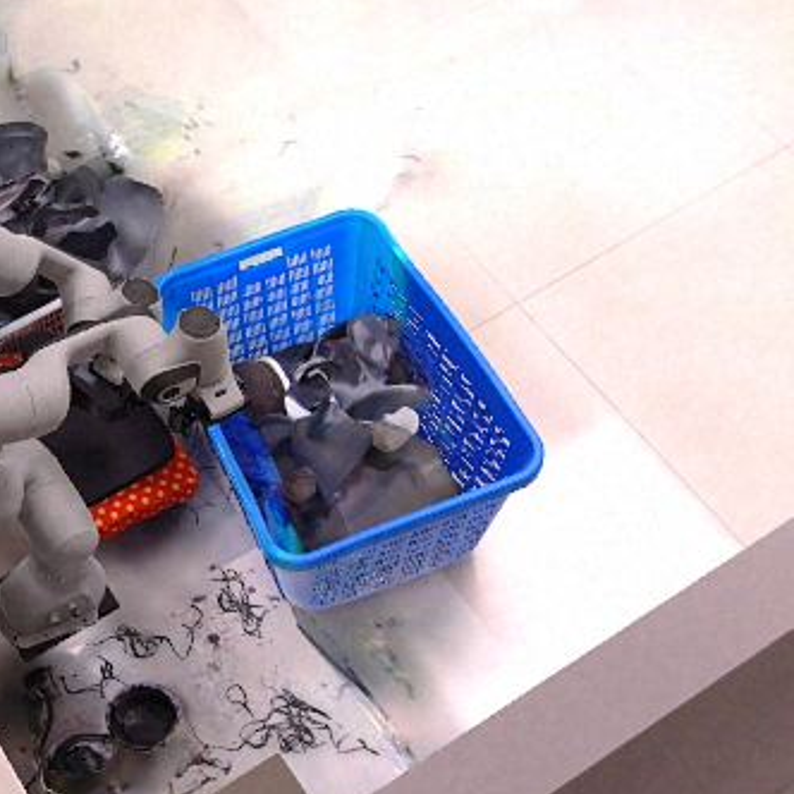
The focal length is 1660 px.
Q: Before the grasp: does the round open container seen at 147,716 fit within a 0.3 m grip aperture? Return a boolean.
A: true
